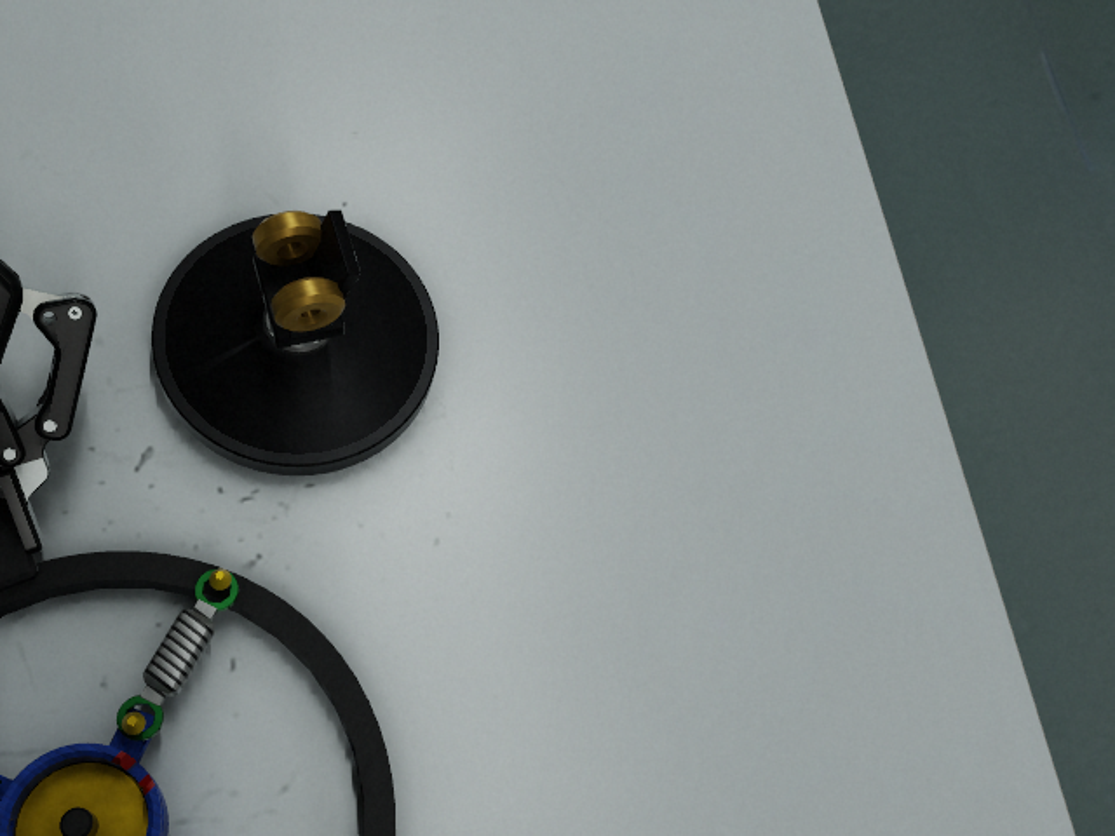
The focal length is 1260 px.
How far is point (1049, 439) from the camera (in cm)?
155.0
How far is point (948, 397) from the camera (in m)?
1.54
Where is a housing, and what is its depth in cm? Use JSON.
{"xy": [13, 796], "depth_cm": 47.6}
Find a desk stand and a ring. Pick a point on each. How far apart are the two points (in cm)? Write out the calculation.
Desk stand: pixel (260, 300), depth ~ 58.0 cm
Ring: pixel (82, 577), depth ~ 52.9 cm
Gap in the image plane ~ 13.7 cm
Depth gap = 58.0 - 52.9 = 5.1 cm
Straight-line distance = sqrt(gap in the image plane**2 + depth gap**2) = sqrt(13.7**2 + 5.1**2) = 14.6 cm
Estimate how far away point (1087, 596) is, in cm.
147.7
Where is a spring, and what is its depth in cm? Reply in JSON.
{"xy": [178, 657], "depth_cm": 51.5}
